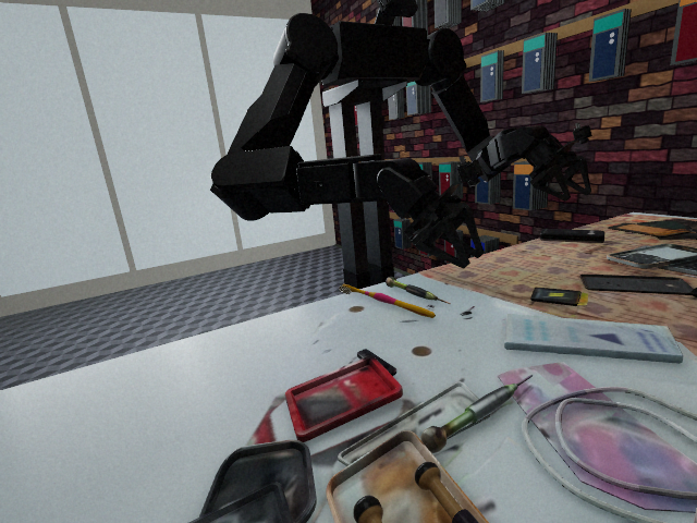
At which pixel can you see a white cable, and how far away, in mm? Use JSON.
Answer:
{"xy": [570, 486], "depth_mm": 257}

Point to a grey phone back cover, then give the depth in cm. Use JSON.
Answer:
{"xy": [607, 282], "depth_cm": 58.6}

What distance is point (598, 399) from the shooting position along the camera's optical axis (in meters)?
0.340

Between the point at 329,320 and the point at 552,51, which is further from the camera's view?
the point at 552,51

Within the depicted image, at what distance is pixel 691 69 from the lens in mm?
1224

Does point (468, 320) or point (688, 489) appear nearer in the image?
point (688, 489)

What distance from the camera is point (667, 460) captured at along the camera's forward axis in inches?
10.75

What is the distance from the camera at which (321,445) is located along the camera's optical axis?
0.321 m

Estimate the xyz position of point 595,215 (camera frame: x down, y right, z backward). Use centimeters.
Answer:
(-19.3, 103.0, -158.9)

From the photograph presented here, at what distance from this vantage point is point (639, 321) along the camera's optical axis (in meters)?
0.466

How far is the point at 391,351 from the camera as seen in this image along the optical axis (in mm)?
455

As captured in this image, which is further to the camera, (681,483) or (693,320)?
(693,320)

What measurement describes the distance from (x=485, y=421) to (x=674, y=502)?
0.414ft

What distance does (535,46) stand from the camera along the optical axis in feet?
5.116

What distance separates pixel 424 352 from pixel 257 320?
0.855ft

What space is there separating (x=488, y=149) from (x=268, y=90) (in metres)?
0.641

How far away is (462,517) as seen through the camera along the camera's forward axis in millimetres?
229

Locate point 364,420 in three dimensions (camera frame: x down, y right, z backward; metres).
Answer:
(0.144, 0.014, -0.346)

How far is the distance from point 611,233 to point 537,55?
107.6cm

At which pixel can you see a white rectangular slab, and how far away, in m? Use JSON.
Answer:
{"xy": [663, 342], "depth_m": 0.401}

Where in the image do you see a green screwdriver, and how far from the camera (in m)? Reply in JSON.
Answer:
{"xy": [488, 404], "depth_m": 0.326}
